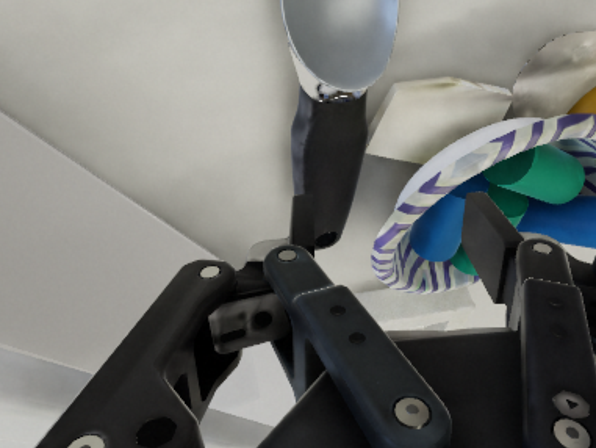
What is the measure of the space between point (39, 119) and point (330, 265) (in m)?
0.189

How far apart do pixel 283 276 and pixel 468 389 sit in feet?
0.157

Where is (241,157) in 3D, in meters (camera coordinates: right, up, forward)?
(-0.027, 0.034, 0.243)

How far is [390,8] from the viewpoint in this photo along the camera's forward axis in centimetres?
17.5

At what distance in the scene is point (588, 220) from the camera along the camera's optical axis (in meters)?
0.244

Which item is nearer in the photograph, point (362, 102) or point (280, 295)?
point (280, 295)

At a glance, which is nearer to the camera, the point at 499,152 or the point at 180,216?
the point at 499,152

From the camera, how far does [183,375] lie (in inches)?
4.04

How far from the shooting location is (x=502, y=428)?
0.259 feet

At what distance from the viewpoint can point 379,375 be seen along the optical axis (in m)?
0.081

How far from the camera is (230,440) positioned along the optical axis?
0.647 feet

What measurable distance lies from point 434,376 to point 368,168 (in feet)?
0.602

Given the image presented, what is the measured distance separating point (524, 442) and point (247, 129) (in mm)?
184

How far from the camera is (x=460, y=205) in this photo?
23.1 centimetres

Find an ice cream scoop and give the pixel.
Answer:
(332, 0)

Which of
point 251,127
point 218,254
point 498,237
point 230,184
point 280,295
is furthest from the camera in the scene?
point 218,254

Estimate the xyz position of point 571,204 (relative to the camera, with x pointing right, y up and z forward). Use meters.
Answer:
(0.152, 0.011, 0.253)

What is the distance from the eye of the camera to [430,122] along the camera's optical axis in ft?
0.767
